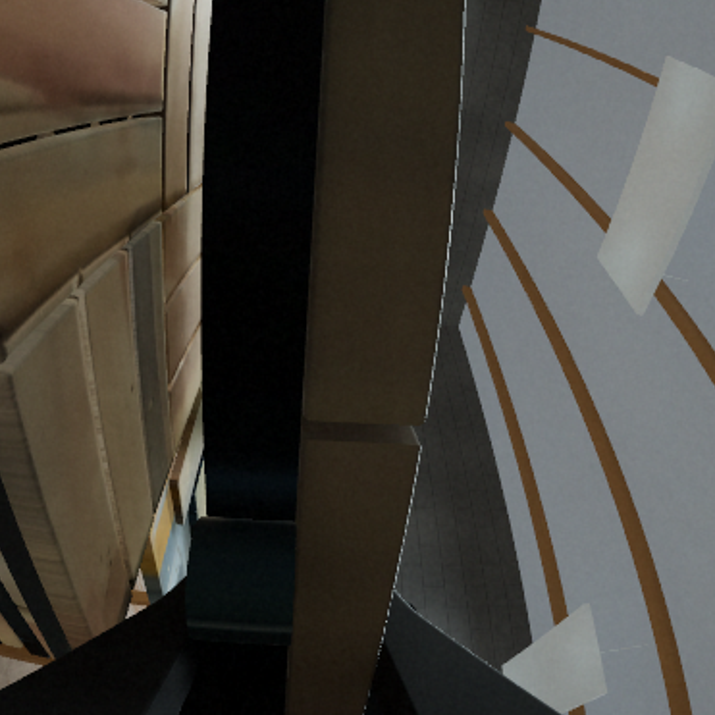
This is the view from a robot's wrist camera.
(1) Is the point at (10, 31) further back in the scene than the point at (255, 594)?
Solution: yes
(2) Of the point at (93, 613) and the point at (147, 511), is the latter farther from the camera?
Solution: yes
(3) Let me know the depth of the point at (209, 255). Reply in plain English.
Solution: Roughly 4 cm.
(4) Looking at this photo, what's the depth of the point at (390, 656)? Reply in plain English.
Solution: Close to 6 cm.
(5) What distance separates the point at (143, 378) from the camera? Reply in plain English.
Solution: It's roughly 22 cm from the lens.
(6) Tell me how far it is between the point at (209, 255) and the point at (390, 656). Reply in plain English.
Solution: ~5 cm
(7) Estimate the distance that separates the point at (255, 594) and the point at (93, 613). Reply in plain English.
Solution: About 16 cm, straight-line.
